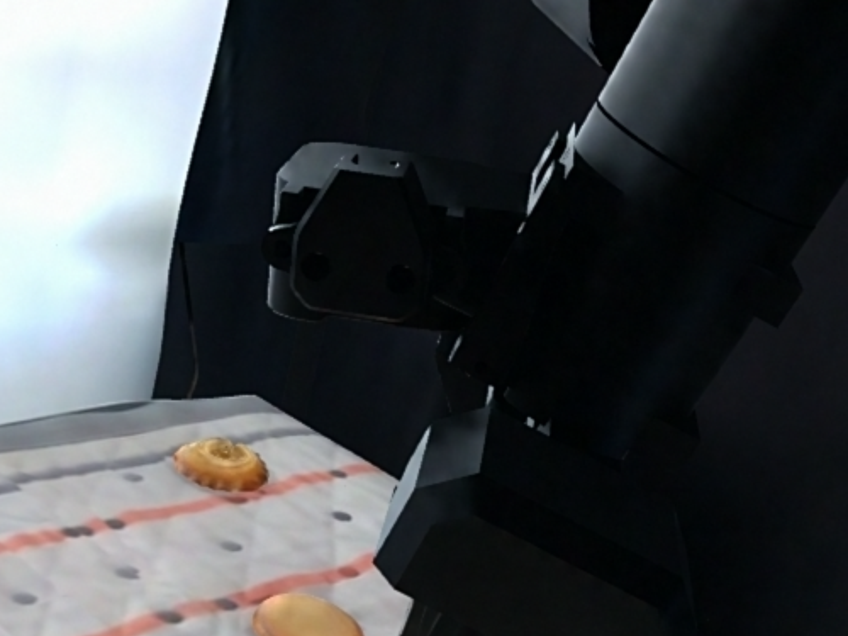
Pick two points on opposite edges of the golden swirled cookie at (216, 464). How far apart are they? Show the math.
Actual size ≈ 4.2 cm
Opposite edges: (174, 464), (265, 464)
Size in pixels = 265 - 174 = 91 px
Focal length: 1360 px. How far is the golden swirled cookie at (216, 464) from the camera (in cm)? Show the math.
Distance from the camera = focal length · actual size / size in pixels = 1360 · 4.2 / 91 = 62.8 cm
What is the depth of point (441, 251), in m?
0.29
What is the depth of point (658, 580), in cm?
25.5
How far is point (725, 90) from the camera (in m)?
0.28
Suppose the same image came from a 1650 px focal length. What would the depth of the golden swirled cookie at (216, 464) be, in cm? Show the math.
Distance from the camera = focal length · actual size / size in pixels = 1650 · 4.2 / 91 = 76.2 cm
